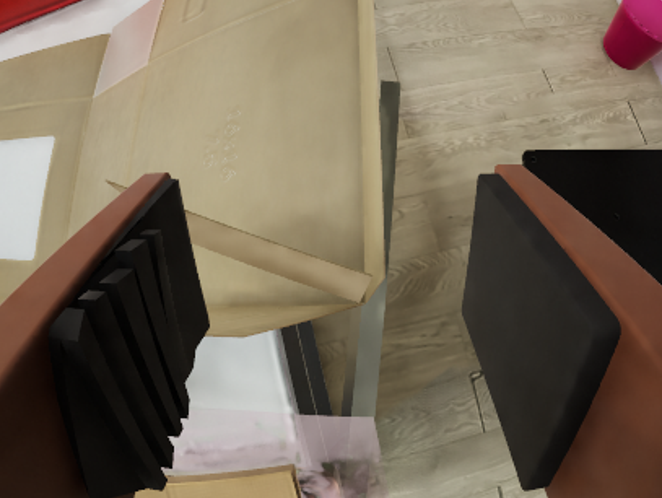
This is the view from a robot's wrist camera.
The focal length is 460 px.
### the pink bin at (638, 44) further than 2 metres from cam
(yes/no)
No

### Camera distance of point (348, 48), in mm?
About 195 millimetres from the camera.

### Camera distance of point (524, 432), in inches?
1.8 inches from the camera.

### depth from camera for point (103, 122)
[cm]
Its depth is about 29.4 centimetres.

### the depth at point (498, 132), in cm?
About 117.5 centimetres.

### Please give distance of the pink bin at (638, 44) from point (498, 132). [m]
That's roughly 0.563 metres.

